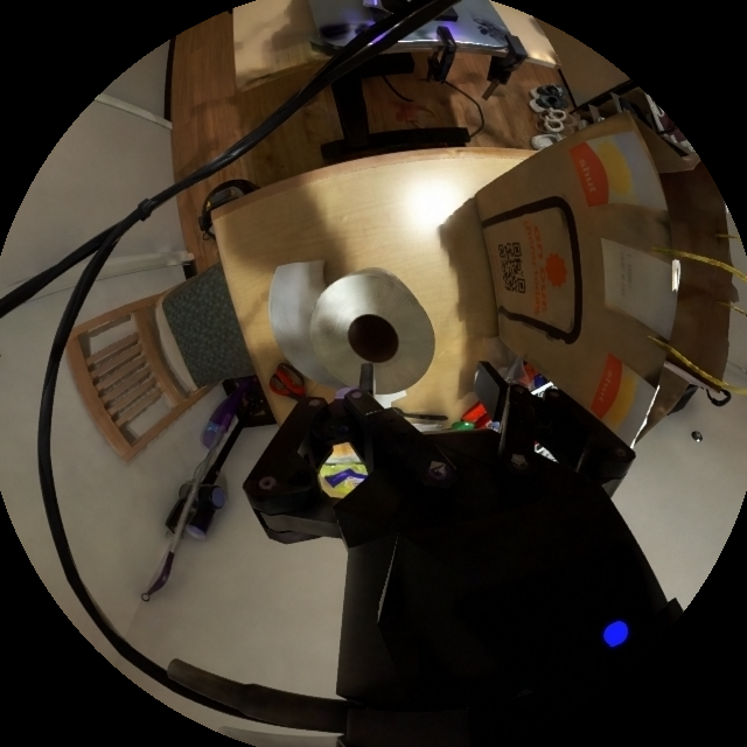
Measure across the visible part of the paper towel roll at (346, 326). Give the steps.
Physical size ≈ 15.3 cm
Opposite edges: (269, 317), (435, 338)
Size in the image = sqrt((435 - 269)^2 + (338 - 317)^2) = 167 px
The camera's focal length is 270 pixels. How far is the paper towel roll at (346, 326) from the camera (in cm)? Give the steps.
Distance = focal length * physical size / size in the image = 270 * 15.3 / 167 = 24.7 cm
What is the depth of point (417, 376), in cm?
24.4
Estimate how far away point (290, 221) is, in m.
0.43
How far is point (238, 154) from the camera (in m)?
0.09
